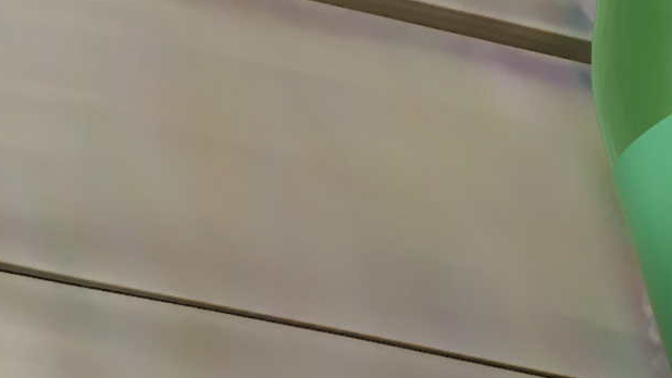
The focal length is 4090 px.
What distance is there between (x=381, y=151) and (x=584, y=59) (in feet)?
0.130

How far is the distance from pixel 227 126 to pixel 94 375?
4.2 cm

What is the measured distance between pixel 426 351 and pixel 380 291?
1.0 cm

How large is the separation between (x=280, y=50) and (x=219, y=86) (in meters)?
0.011

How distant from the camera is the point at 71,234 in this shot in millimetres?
542

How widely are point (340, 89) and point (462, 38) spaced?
0.021m

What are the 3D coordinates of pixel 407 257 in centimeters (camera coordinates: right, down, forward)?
(1.0, 0.9, 55.8)

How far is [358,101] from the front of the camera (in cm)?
56.3

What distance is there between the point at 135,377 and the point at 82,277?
0.015 m

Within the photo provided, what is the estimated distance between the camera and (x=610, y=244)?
1.868ft

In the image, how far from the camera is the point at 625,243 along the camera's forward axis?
570 mm

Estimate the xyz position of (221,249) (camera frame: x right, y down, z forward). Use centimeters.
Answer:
(-1.5, 0.8, 54.8)

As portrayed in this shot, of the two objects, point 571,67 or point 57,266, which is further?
point 571,67

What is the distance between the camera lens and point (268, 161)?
0.555 m

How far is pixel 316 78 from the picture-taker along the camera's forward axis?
1.844ft

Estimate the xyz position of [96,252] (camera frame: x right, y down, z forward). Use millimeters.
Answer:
(-32, 8, 542)

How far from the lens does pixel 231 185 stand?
0.552 m

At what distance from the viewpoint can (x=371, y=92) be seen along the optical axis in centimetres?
56.4

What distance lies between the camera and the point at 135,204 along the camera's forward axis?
0.546 metres
